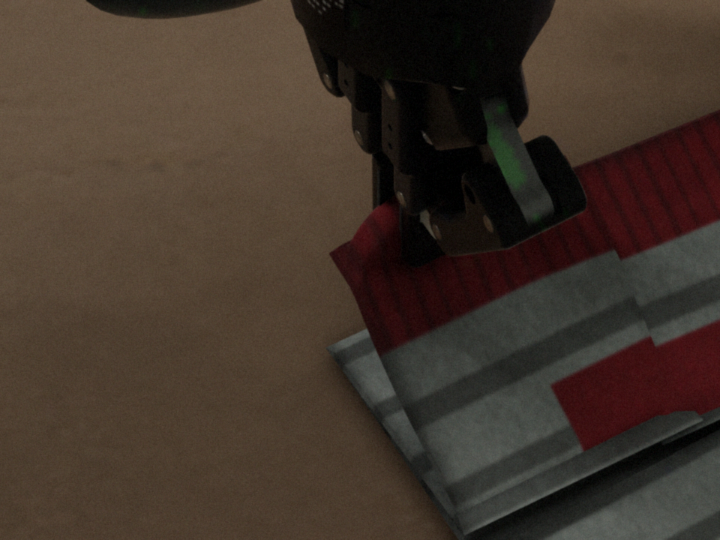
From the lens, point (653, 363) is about 46.2 inches away.
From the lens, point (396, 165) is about 42.8 inches away.
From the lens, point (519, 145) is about 41.4 inches away.
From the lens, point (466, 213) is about 42.2 inches away.
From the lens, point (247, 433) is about 47.1 inches away.
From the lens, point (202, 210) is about 49.0 inches away.
